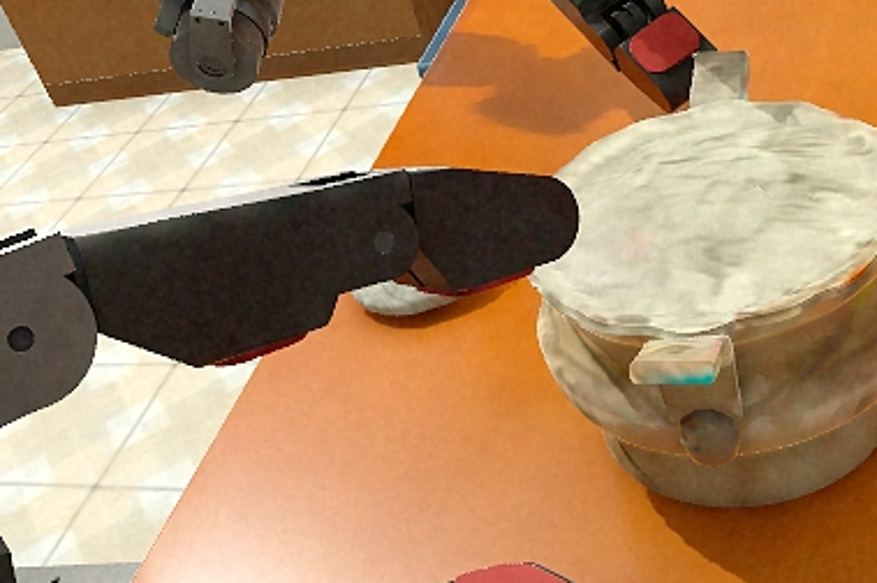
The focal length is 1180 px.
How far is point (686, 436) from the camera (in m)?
0.455
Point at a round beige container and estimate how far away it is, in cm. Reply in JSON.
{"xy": [690, 327], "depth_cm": 42.9}
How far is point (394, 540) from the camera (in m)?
0.544
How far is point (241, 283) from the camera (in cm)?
29.5
